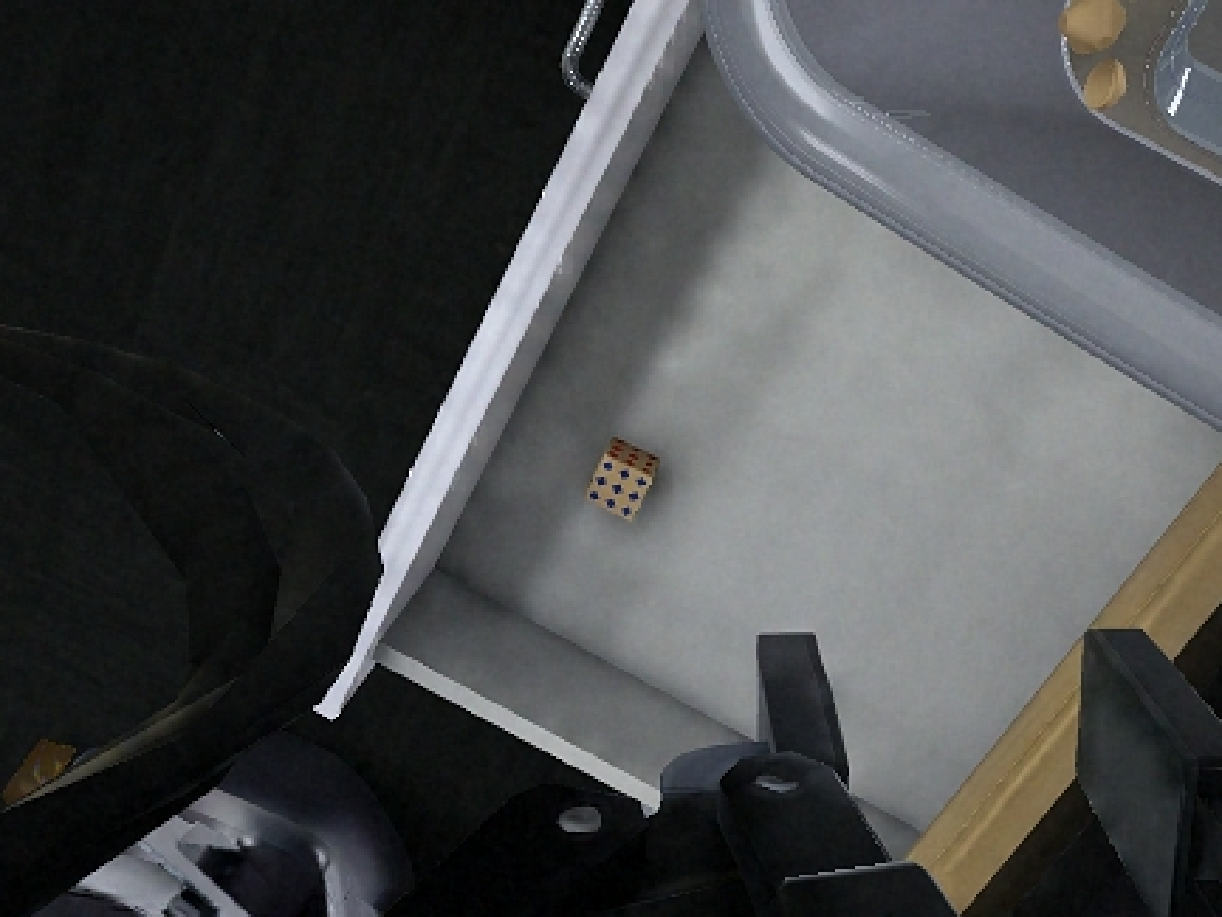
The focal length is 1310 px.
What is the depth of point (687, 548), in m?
0.73
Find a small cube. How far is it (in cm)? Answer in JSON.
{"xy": [630, 464], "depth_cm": 68.8}
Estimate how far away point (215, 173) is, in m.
1.40
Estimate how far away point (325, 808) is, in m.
1.60
